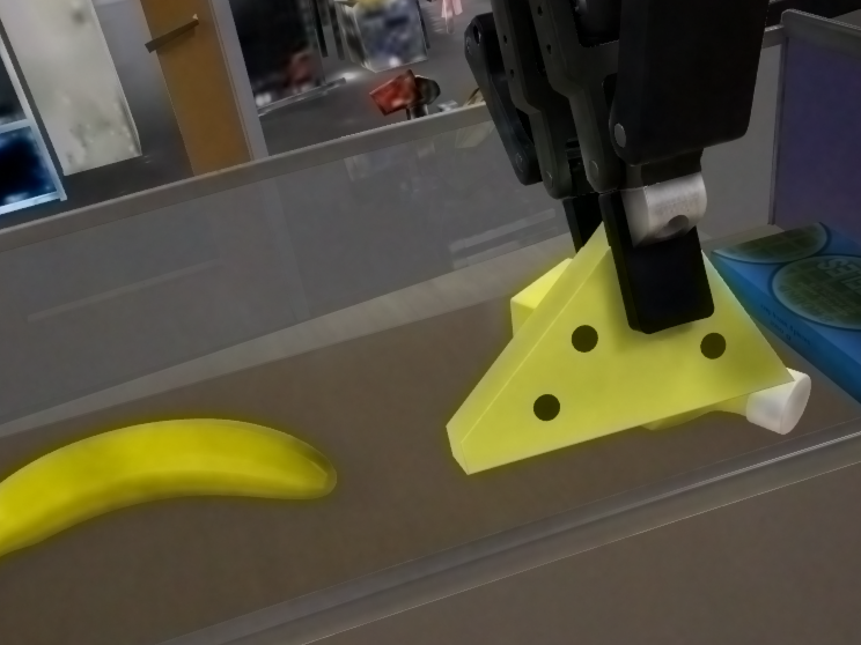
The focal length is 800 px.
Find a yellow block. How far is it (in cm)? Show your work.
Pixel: (552, 379)
Endpoints: (576, 254), (627, 428)
Apparent size = √((627 - 576)² + (428 - 254)²) = 181 px
True size ≈ 4.9 cm
Depth = focal length × true size / apparent size = 800 × 4.9 / 181 = 21.7 cm
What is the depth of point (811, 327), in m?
0.378
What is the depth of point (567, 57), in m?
0.187
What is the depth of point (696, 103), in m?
0.168
